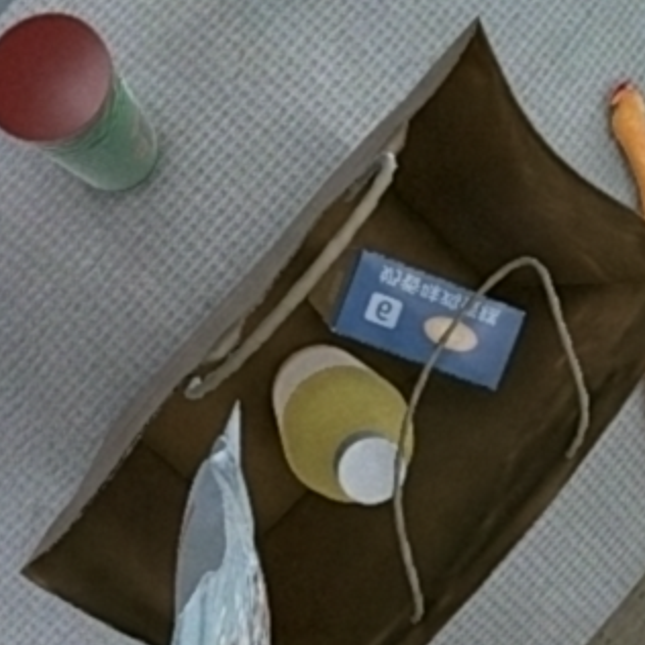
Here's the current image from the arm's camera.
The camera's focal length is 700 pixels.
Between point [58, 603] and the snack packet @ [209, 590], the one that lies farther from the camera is point [58, 603].
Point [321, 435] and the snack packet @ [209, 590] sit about 9.1 inches from each other.
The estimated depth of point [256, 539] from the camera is 21.2 inches.
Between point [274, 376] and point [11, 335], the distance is 8.3 inches.
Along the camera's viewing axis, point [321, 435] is 13.4 inches out.
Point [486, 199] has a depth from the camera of 14.8 inches.
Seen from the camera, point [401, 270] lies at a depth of 13.6 inches.
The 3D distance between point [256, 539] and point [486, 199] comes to 12.7 inches.
